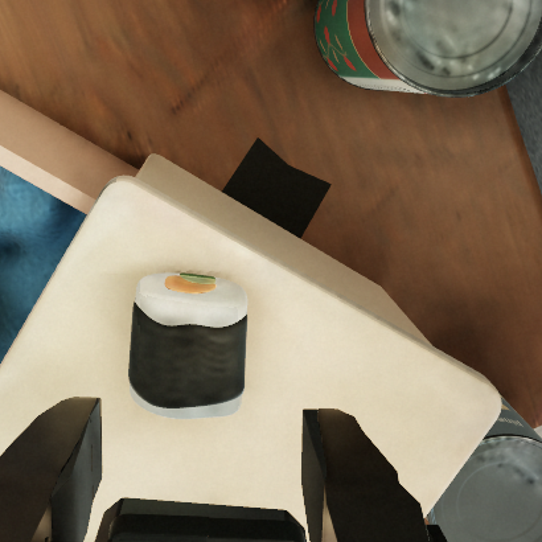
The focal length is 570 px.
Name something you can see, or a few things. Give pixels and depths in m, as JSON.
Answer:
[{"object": "sushi", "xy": [167, 312], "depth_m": 0.154}]

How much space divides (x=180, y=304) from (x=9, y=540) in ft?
0.22

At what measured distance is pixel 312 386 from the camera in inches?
7.69

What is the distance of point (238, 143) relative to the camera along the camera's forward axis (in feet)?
0.86

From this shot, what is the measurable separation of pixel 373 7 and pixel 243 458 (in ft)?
0.50

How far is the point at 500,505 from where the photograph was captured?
28.2 cm

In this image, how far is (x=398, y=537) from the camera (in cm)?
11.3

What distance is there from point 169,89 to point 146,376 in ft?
0.48

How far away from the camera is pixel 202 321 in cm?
15.4

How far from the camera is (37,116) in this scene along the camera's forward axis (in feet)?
0.77

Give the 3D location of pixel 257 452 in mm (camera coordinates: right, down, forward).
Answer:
(-7, 56, 201)

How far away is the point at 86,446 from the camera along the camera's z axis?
0.435 feet

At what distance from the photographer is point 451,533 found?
0.28m

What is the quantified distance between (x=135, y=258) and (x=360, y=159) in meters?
0.14

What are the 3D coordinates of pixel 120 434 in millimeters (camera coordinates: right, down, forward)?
(-50, 50, 193)
